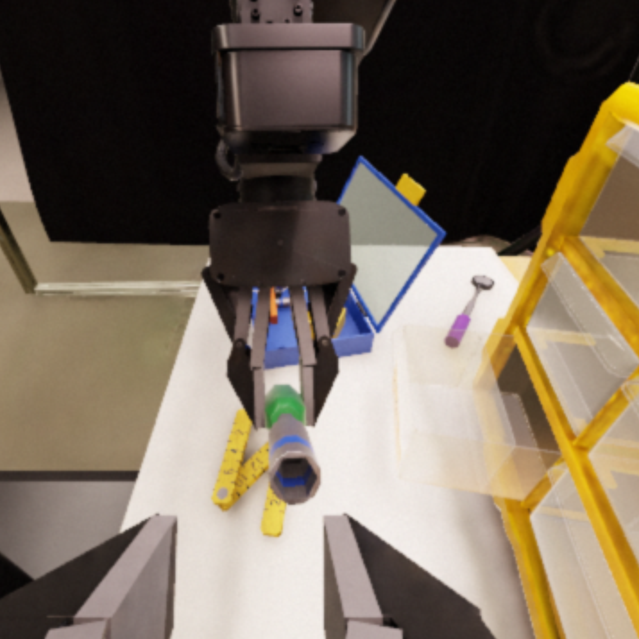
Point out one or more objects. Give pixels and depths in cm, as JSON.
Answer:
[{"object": "ruler", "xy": [228, 489], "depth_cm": 34.7}, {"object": "socket", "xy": [299, 471], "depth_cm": 16.9}]

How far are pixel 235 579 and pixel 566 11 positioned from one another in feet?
6.224

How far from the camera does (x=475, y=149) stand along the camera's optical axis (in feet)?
5.229

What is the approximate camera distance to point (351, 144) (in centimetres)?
149.8

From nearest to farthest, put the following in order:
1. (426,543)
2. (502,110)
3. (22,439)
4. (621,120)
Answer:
(621,120), (426,543), (22,439), (502,110)

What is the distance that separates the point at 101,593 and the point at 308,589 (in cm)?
29.3

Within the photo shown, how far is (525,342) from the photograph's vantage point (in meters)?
0.357

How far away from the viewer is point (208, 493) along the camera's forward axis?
35.7cm

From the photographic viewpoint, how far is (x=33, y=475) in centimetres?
74.3

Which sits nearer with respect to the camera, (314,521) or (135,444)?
(314,521)

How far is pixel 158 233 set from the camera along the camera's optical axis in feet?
5.639

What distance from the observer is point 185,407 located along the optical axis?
420mm

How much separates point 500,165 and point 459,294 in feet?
4.614

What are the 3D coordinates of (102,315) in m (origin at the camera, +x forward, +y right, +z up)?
(1.391, -0.852, 0.028)

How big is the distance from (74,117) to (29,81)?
18.4 centimetres

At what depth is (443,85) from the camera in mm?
1388

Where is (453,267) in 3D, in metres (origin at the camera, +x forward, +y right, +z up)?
(0.657, 0.215, 0.096)

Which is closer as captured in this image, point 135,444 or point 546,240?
point 546,240
